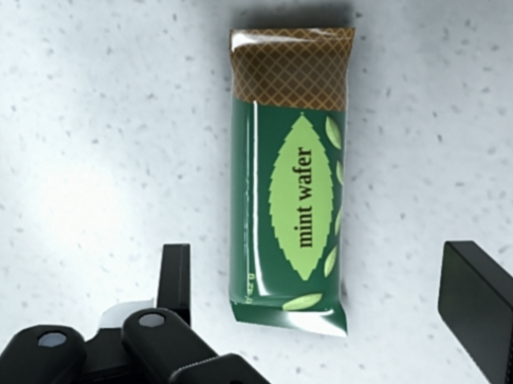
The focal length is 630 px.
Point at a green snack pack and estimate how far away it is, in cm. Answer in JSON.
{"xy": [286, 271], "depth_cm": 24.3}
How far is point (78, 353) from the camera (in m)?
0.11
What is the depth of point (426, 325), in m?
0.27
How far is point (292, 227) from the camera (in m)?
0.24
